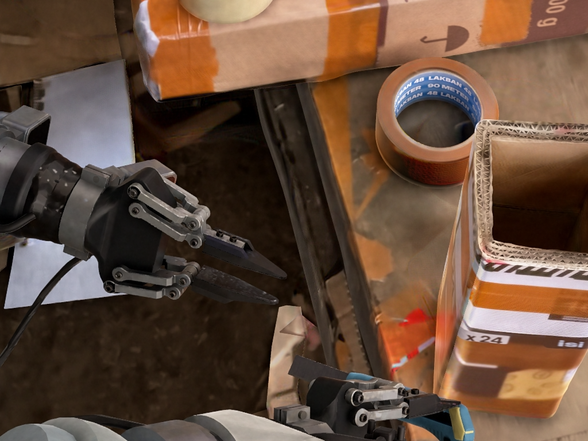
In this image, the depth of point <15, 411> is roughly 4.7 feet.
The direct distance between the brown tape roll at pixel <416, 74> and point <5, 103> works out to 1.8 feet.
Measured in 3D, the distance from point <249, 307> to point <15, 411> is 0.8 feet.
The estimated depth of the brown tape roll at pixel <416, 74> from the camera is 4.0 feet.
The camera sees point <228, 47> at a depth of 4.0 feet.
